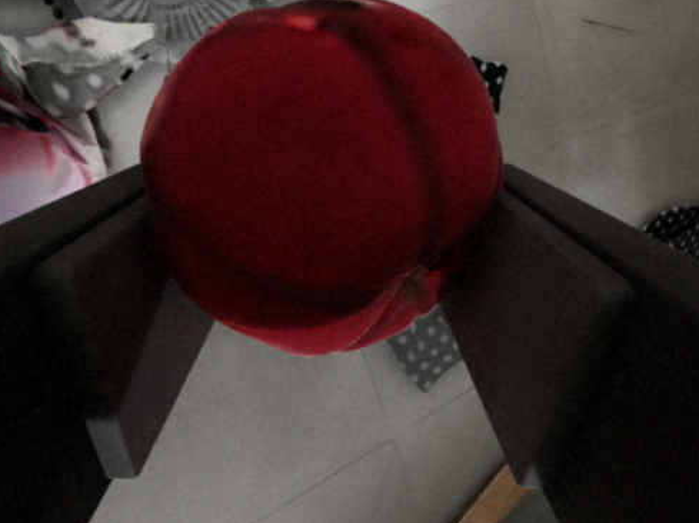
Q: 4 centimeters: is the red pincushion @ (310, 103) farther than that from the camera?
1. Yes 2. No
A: 2. No
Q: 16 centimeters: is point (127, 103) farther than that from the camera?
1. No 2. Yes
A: 1. No
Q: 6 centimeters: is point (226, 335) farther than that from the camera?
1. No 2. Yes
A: 2. Yes
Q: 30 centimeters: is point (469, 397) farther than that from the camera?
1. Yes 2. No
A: 2. No
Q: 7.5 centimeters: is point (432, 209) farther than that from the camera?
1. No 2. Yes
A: 1. No
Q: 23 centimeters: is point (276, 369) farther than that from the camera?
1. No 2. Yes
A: 1. No
